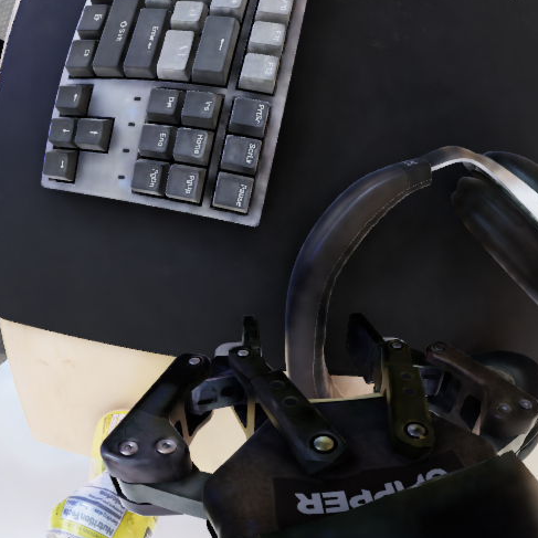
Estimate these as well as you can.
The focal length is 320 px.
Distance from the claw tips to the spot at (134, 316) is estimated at 0.11 m.
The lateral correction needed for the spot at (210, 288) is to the left.
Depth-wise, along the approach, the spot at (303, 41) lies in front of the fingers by 0.03 m.
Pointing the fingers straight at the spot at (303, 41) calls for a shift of 0.00 m to the right and 0.17 m up.
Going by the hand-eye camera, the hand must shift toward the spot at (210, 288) up.
